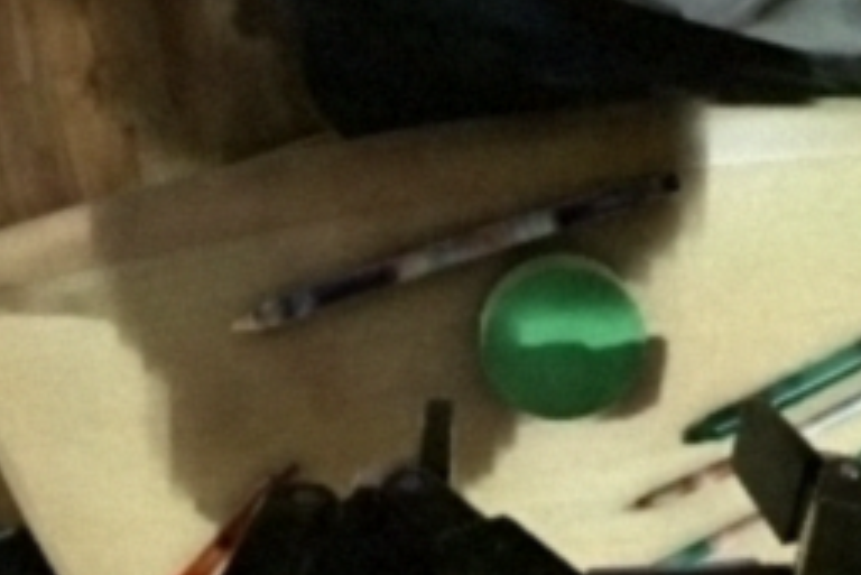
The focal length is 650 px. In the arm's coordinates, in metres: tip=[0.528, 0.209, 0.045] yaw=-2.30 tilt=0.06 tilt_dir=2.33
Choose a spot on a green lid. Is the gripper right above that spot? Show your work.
Green lid: at (576, 351)
Spot straight below the gripper: (570, 329)
Offset right in the image ≈ 0.003 m
Offset up in the image ≈ -0.008 m
Image right, in the arm's axes = (cos(yaw), sin(yaw)) = (cos(-2.30), sin(-2.30)) = (-0.666, -0.746)
Image up, in the arm's axes = (-sin(yaw), cos(yaw)) = (0.746, -0.666)
Move = offset right · image right + offset up · image up = 0.003 · (-0.666, -0.746) + (-0.008) · (0.746, -0.666) = (-0.008, 0.003) m
New position = tip + move = (0.528, 0.209) + (-0.008, 0.003) = (0.520, 0.212) m
Length of the move = √((-0.008)² + 0.003²) = 0.009 m
Lined up (within 0.02 m)? 0.009 < 0.02, so yes
